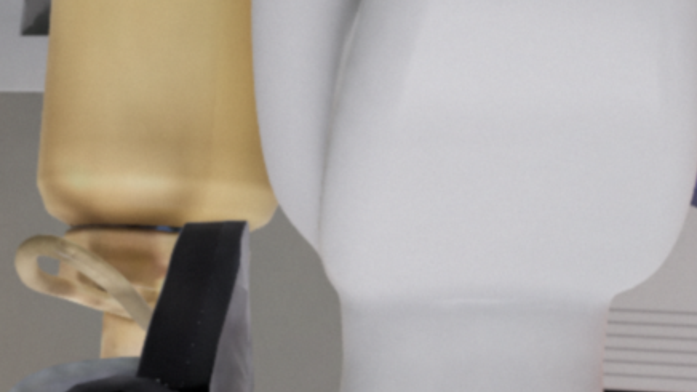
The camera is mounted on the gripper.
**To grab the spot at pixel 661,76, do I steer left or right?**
right

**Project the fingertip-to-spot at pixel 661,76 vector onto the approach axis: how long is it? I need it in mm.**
about 59 mm

